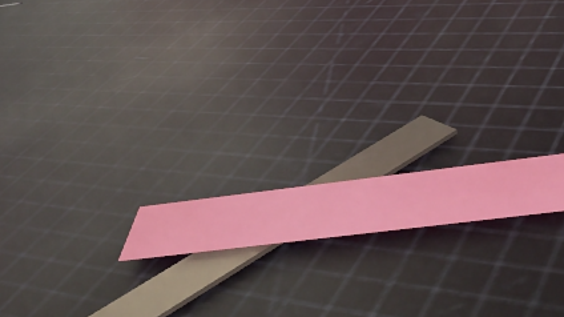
The point at column 391, row 68 vs the point at column 206, row 251: is the first one nearer the camera? Return a boolean. -> false
The point at column 394, row 73 vs the point at column 490, row 124: is the first one nearer the camera? Return a boolean. -> false
The point at column 208, row 104 vs the point at column 438, row 245: is the first one nearer the camera? Return a boolean. -> false
Along the viewing direction, how far away is the point at column 123, row 249? (in m) Round it. Answer in a sentence. -> Seen from the camera, the point at column 123, row 249 lies at a depth of 0.22 m.
